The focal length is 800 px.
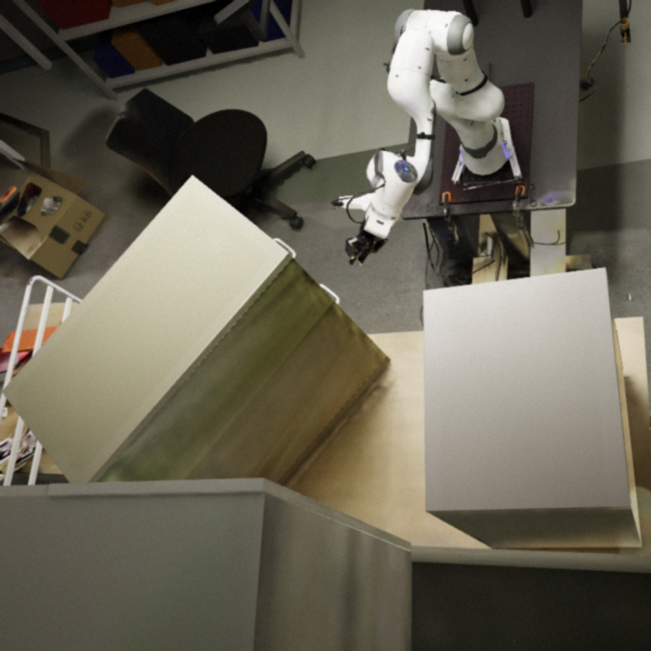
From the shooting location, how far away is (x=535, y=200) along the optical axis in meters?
2.634

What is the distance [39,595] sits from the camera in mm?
1196

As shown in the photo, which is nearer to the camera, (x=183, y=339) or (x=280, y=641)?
(x=280, y=641)

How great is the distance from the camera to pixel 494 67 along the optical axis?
2896 millimetres

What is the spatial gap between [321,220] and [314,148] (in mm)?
426

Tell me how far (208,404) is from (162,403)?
0.499 ft

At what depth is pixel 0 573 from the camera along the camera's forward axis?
1.237 m

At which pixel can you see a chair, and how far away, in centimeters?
[228, 136], 360.6 centimeters

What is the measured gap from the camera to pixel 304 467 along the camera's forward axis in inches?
95.76

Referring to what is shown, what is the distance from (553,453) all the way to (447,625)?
1702 mm

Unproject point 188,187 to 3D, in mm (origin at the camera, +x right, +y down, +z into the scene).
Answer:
(-339, -341, 1972)

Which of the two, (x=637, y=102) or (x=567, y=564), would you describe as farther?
(x=637, y=102)

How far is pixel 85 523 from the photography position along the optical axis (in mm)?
1212

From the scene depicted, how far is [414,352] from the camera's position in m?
2.432

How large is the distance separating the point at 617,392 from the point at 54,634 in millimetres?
1056

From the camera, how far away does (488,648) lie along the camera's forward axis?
2.885 meters

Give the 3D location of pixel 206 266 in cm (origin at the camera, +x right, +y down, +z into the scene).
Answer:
(-27.9, -13.8, 186.3)

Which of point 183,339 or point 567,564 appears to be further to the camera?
point 567,564
